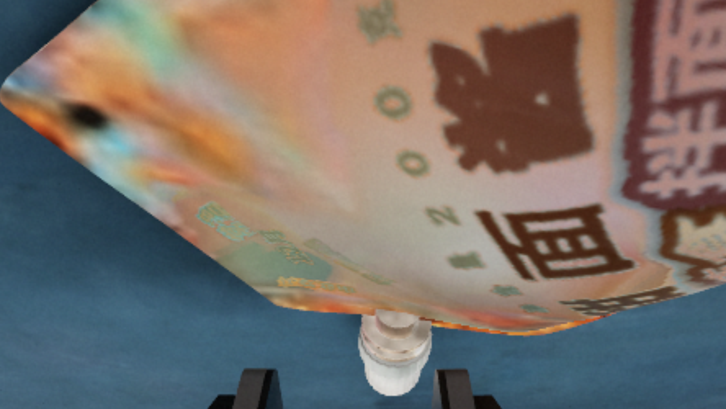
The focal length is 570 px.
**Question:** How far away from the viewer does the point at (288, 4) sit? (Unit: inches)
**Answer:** 2.7 inches

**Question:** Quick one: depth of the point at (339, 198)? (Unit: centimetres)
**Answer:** 8.7 centimetres

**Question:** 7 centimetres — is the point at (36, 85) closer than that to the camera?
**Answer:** nope

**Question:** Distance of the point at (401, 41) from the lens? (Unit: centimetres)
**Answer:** 6.5 centimetres

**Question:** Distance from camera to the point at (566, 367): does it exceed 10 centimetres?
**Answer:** yep

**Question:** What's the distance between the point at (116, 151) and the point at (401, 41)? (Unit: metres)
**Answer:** 0.056 metres

